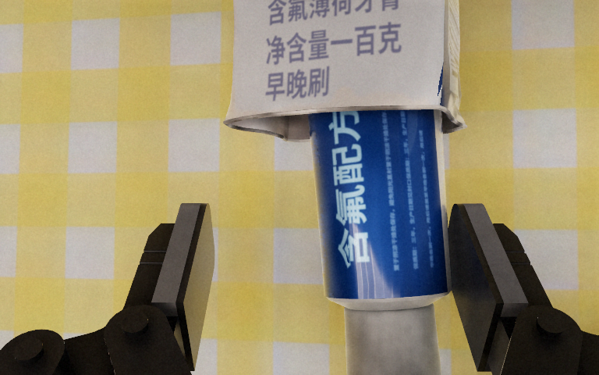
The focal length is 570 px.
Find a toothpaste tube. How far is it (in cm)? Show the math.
Pixel: (381, 184)
Endpoints: (317, 213), (446, 205)
Size in pixels = √((446 - 317)² + (213 - 205)²) = 129 px
True size ≈ 3.3 cm
Distance = focal length × true size / size in pixels = 570 × 3.3 / 129 = 14.6 cm
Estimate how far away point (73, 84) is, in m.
0.302
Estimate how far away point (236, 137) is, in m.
0.285
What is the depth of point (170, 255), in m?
0.129
